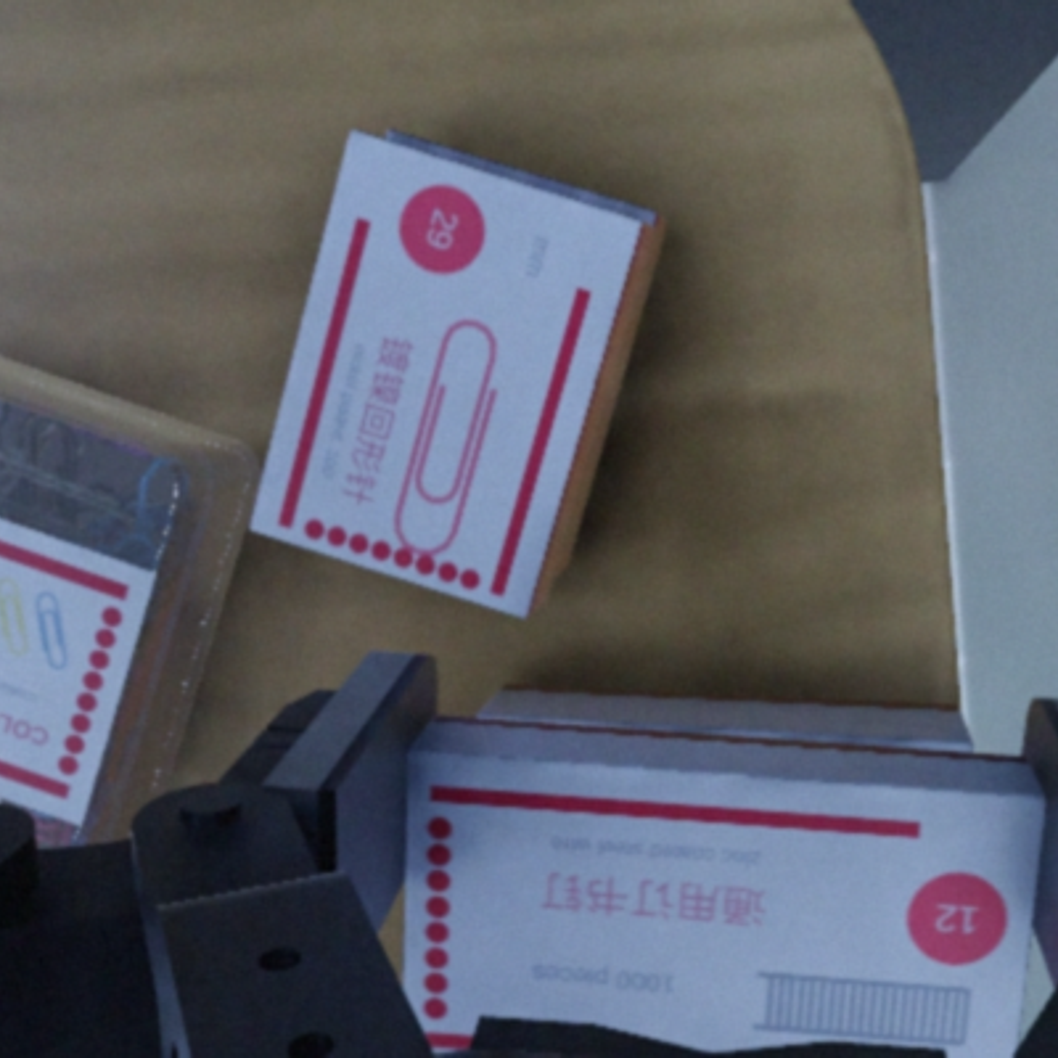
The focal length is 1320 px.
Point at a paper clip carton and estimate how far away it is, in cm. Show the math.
Location: (432, 255)
Edges: (386, 573), (504, 177)
Span in the image = √((504 - 386)² + (573 - 177)²) = 413 px
True span ≈ 5.2 cm
Distance from the camera = focal length · true span / span in the image = 1320 · 5.2 / 413 = 16.6 cm
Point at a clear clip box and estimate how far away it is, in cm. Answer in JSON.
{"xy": [162, 731], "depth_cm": 19.0}
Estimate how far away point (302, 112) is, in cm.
18.9
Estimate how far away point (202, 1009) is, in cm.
7.5
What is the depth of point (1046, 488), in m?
1.14
